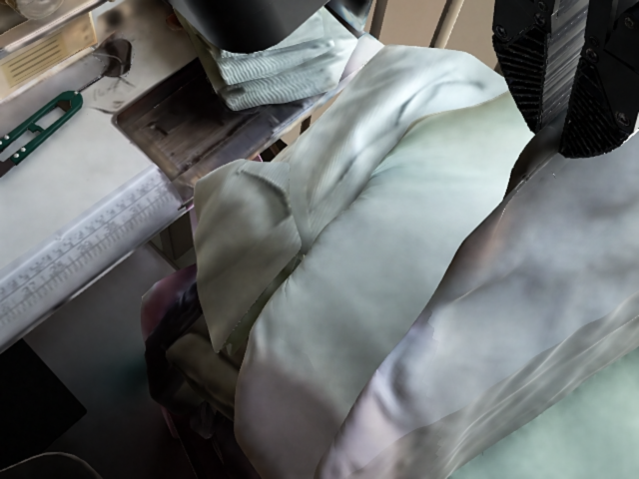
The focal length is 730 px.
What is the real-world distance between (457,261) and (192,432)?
0.609 m

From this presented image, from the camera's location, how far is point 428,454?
13.13 inches

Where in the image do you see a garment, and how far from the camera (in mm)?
[245,193], 499 mm

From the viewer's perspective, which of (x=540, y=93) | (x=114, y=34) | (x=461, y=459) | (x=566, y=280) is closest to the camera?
(x=540, y=93)

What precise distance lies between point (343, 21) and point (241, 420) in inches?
18.88

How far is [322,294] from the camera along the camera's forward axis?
0.429 meters

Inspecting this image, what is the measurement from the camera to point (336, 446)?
0.286 metres

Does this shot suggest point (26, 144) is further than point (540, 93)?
Yes

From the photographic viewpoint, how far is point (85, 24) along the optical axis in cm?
64.2

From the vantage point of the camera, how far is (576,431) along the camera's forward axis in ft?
1.374

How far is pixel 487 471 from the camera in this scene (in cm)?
40.5

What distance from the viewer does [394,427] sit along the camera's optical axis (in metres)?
0.298

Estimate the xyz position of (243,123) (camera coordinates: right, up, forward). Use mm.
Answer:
(-71, 107, 675)

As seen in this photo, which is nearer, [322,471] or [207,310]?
[322,471]

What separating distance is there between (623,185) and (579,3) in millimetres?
101

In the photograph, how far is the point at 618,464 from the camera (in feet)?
1.341

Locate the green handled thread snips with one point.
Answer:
[70,104]

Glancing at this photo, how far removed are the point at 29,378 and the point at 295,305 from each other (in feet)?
2.997

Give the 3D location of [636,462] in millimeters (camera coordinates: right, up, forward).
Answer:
(178, -125, 410)
